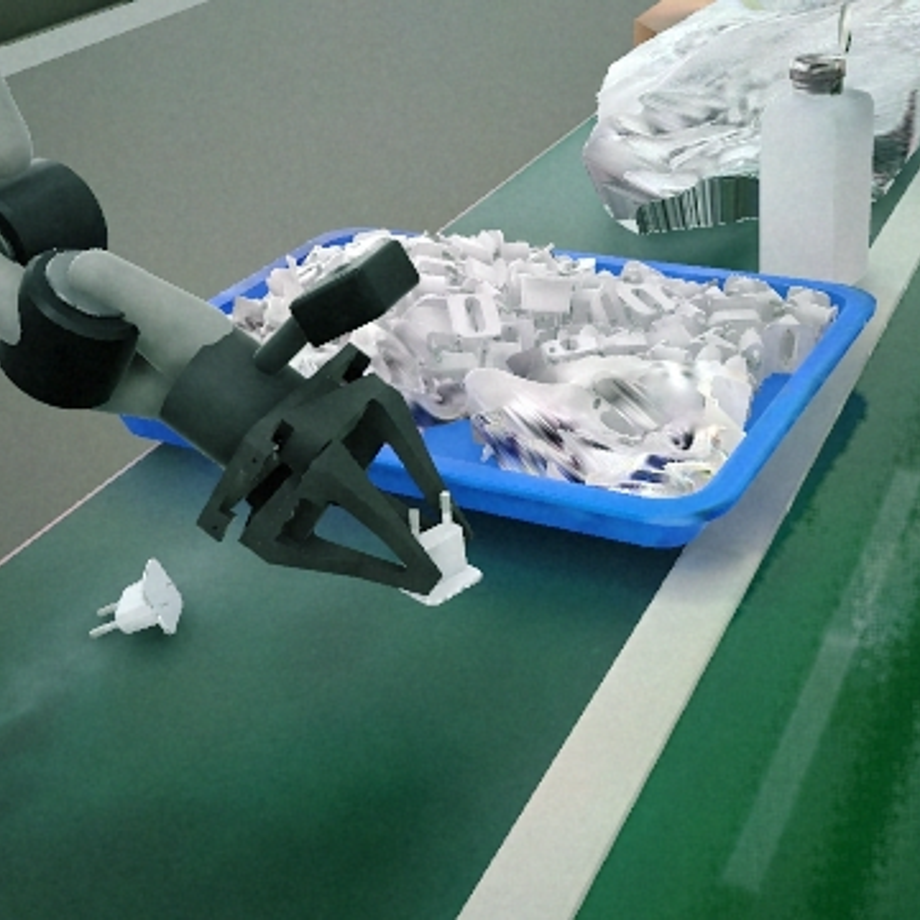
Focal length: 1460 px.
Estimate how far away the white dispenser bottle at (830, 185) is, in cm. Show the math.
Real span ~ 8.3 cm
Opposite edges: (759, 182), (870, 187)
Span in the image = sqrt((870 - 759)**2 + (187 - 182)**2) = 111 px
Distance from the camera = focal length * real span / span in the image = 1460 * 8.3 / 111 = 109.2 cm
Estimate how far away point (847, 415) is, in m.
0.92
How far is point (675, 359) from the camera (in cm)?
89.3
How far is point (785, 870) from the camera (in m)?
0.58
